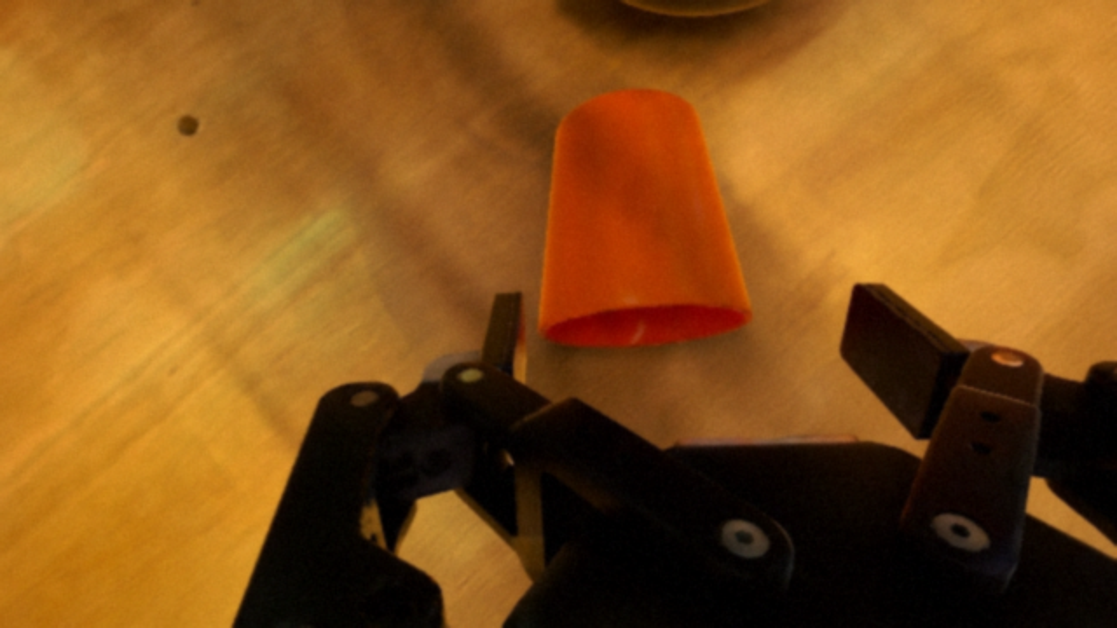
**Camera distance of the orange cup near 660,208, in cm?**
19.7 cm

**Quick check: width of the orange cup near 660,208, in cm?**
6.2 cm

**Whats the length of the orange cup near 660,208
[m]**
0.103 m

